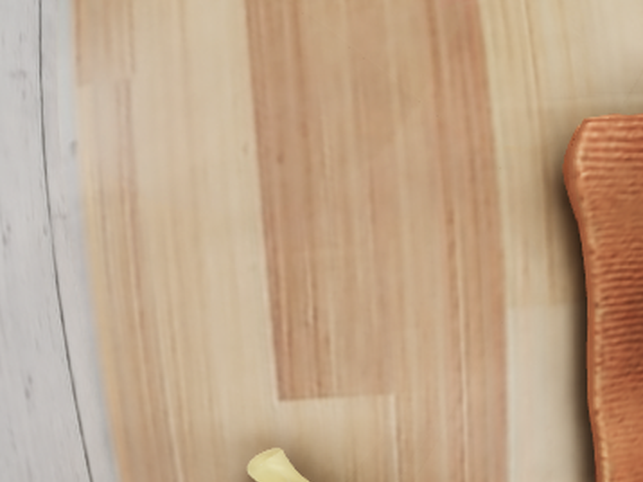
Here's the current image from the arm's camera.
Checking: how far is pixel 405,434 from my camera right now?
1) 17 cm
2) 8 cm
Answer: 1) 17 cm
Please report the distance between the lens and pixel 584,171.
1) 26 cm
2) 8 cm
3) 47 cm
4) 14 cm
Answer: 4) 14 cm
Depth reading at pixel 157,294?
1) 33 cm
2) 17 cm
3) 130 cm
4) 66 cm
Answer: 2) 17 cm
